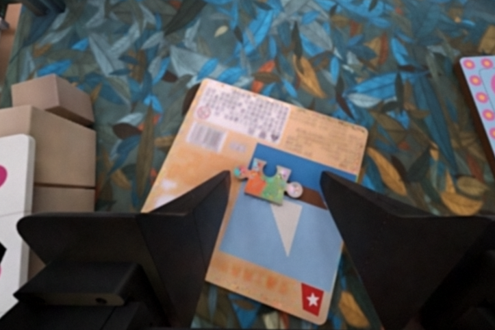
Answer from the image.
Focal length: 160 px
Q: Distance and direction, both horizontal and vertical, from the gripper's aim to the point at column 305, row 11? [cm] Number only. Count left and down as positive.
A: (-3.4, -12.2)
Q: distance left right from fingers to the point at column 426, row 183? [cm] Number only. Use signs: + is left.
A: -12.3
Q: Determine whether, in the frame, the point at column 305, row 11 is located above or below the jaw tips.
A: above
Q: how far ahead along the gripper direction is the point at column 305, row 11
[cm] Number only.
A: 12.0
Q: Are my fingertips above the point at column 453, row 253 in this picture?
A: yes
